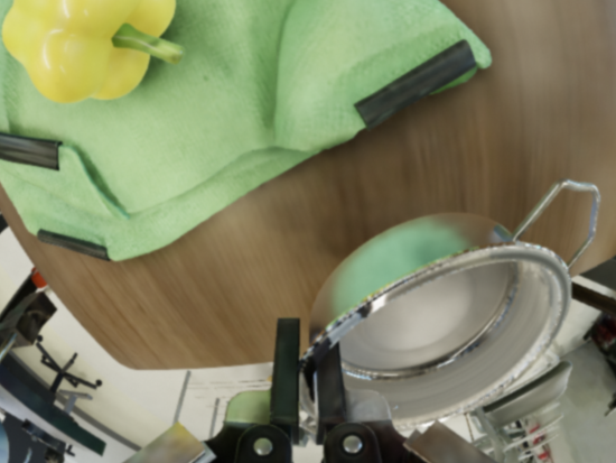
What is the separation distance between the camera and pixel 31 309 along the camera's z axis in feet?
0.529

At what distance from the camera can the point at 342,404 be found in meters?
0.064

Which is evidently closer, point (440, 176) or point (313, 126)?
point (313, 126)

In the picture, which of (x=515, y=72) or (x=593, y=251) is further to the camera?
(x=593, y=251)

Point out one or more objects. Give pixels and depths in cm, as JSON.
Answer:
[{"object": "silver pot", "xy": [457, 305], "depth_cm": 10.5}, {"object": "yellow bell pepper", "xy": [75, 47], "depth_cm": 4.3}]

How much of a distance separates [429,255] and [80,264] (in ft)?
0.602

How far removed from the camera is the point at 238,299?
0.487ft

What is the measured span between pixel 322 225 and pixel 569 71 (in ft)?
0.467

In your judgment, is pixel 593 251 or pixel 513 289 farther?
pixel 593 251

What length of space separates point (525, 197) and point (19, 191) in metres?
0.269

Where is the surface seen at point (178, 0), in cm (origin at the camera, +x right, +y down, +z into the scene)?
(-4.4, -7.9, 7.1)

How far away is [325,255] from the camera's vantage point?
0.435ft

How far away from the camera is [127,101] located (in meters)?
0.089

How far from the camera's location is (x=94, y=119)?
0.091m

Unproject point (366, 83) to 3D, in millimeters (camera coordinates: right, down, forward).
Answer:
(17, -42, 75)

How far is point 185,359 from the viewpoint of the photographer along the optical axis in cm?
18.3

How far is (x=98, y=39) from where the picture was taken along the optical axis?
0.049 metres

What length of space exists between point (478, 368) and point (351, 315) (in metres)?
0.095
